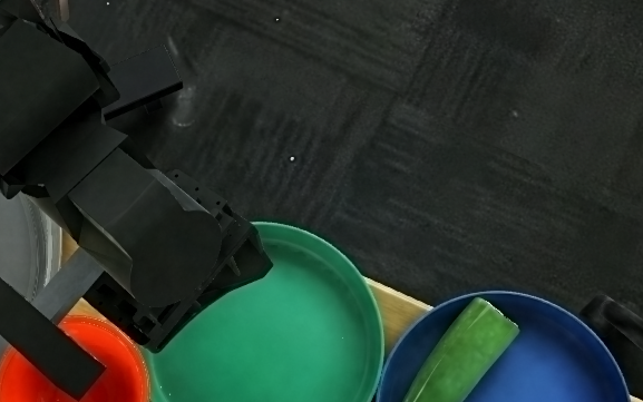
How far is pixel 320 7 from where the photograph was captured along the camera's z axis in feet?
5.687

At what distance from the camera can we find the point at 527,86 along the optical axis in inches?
67.30

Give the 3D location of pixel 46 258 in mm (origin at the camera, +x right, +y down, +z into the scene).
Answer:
(-212, 44, 813)

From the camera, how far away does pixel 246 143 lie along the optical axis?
1.662 meters

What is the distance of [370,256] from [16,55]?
1.149 meters

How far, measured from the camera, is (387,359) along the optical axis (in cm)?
79.4

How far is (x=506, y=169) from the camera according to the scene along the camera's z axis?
5.473ft

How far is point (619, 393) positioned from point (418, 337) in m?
0.151

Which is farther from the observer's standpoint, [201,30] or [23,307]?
[201,30]

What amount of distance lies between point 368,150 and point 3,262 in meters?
0.913

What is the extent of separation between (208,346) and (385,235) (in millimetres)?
844

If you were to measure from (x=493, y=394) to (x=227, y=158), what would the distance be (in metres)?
0.913

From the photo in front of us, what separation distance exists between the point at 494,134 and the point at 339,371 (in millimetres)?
941

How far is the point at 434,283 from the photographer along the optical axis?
161.1cm

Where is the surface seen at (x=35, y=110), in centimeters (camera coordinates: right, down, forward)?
(-13.7, -4.3, 50.7)

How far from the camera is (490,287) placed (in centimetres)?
161.4

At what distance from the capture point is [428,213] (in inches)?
64.67

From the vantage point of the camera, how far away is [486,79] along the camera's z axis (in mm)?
1710

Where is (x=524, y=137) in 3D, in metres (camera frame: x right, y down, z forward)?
(0.310, -0.097, 1.685)
